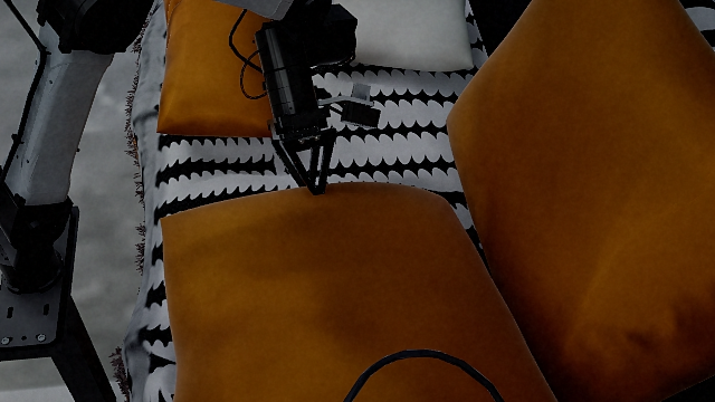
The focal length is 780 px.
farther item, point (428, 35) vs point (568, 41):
Point (428, 35)
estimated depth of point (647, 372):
28.1 inches
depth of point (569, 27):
33.2 inches
